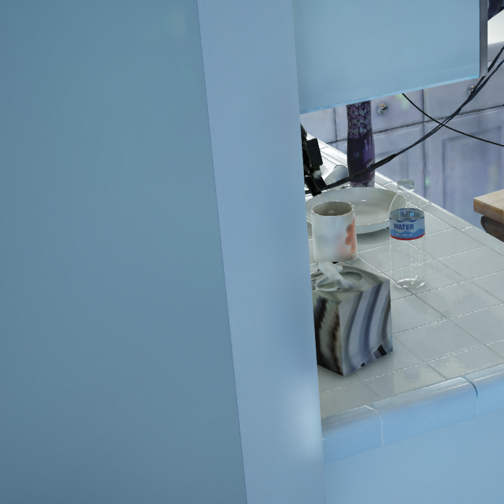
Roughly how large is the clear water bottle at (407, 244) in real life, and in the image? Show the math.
Actual size ≈ 17.9 cm
Endpoints: (405, 190), (409, 288)
Size in the image = sqrt((409 - 405)^2 + (288 - 190)^2) = 98 px
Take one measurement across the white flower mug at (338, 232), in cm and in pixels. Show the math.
Actual size ≈ 8.3 cm
Endpoints: (312, 234), (356, 231)
Size in the image = sqrt((356 - 312)^2 + (234 - 231)^2) = 44 px
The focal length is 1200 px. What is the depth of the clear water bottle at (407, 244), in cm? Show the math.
Distance from the camera = focal length * actual size / size in the image = 1200 * 17.9 / 98 = 219.2 cm
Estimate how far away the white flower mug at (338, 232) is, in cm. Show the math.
Distance from the camera = focal length * actual size / size in the image = 1200 * 8.3 / 44 = 226.4 cm
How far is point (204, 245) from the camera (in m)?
1.485
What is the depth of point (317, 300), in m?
1.846
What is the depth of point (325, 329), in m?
1.855
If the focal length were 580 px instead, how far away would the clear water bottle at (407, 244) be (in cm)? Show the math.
Distance from the camera = focal length * actual size / size in the image = 580 * 17.9 / 98 = 105.9 cm
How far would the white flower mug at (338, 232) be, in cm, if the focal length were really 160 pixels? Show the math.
Distance from the camera = focal length * actual size / size in the image = 160 * 8.3 / 44 = 30.2 cm
